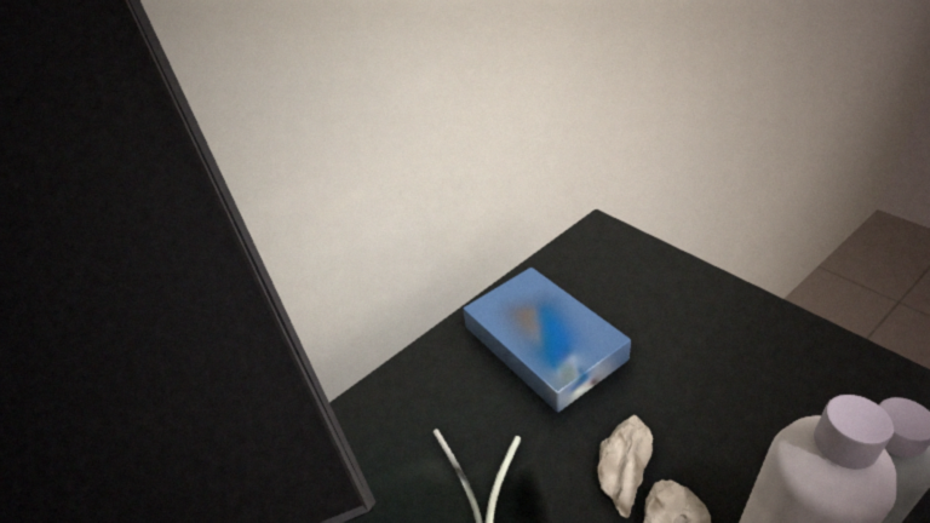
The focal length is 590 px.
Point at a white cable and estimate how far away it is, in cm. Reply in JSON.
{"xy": [478, 515], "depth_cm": 37.3}
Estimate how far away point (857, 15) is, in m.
0.975
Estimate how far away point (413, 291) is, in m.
0.577
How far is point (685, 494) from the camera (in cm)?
35.8
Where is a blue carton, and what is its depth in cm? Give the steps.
Pixel: (554, 327)
Edges: (498, 287), (599, 381)
Apparent size = √((599 − 498)² + (381 − 287)²) = 138 px
Physical size ≈ 11.6 cm
Distance from the camera = focal length × physical size / apparent size = 590 × 11.6 / 138 = 49.6 cm
